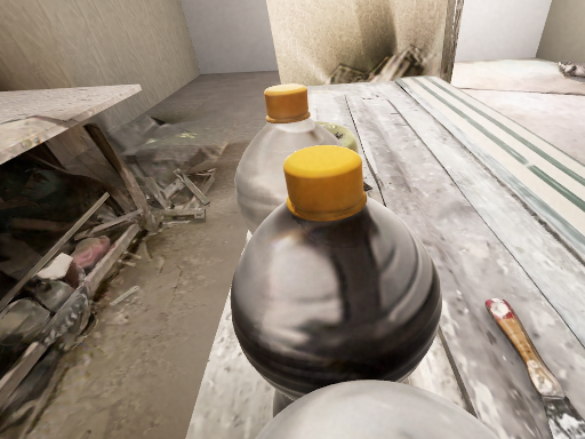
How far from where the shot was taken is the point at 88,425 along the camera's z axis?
1081 millimetres

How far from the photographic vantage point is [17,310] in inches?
49.69

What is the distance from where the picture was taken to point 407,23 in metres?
1.53

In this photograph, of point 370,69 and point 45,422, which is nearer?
point 45,422

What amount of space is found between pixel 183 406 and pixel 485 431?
1.19 m

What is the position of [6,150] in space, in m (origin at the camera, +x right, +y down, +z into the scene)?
(-0.869, -0.221, 1.117)

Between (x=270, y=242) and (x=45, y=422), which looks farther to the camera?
(x=45, y=422)

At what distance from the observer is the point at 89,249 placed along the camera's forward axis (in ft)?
5.04

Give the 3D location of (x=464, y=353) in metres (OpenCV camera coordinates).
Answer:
(0.179, 0.139, 0.290)

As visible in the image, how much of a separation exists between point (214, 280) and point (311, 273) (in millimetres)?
1454

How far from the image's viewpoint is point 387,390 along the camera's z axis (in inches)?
3.42

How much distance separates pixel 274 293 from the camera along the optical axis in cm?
11.8

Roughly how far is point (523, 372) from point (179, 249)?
64.98 inches

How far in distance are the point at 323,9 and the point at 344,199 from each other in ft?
5.94

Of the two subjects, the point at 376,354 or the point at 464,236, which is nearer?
the point at 376,354

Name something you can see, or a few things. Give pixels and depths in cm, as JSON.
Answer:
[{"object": "small scraper", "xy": [559, 412], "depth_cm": 24.5}]

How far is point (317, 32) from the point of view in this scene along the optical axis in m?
1.61

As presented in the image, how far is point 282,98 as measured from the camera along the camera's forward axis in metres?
0.20
